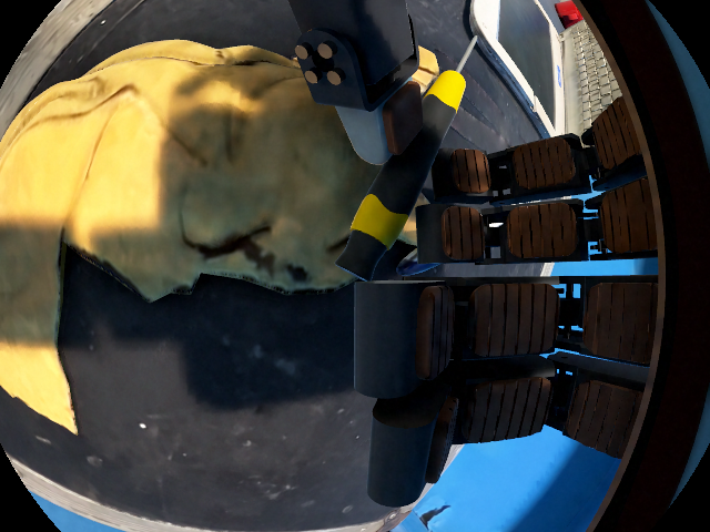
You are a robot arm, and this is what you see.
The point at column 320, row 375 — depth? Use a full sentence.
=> Along the camera's viewing axis, the point at column 320, row 375 is 136 millimeters out.
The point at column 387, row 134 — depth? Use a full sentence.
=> Along the camera's viewing axis, the point at column 387, row 134 is 69 millimeters out.
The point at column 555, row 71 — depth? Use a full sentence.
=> Along the camera's viewing axis, the point at column 555, row 71 is 221 millimeters out.
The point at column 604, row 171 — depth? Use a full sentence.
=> Along the camera's viewing axis, the point at column 604, row 171 is 63 millimeters out.
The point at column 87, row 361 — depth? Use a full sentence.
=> Along the camera's viewing axis, the point at column 87, row 361 is 72 millimeters out.
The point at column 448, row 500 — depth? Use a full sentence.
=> Along the camera's viewing axis, the point at column 448, row 500 is 286 millimeters out.
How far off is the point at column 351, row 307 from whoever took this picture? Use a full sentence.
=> Judging by eye, the point at column 351, row 307 is 138 millimeters from the camera.
